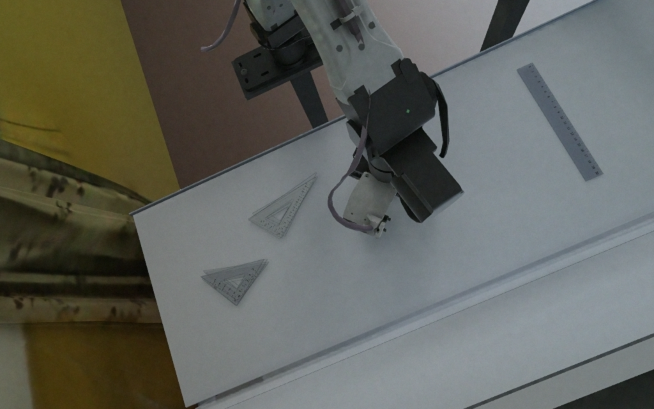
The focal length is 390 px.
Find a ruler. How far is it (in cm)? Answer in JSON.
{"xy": [543, 101], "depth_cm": 61.9}
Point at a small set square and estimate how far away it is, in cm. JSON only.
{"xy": [251, 266], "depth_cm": 63.1}
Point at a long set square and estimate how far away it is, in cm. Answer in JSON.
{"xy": [295, 204], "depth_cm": 64.4}
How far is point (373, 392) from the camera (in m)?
0.23
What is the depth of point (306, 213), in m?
0.65
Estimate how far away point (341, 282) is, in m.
0.61
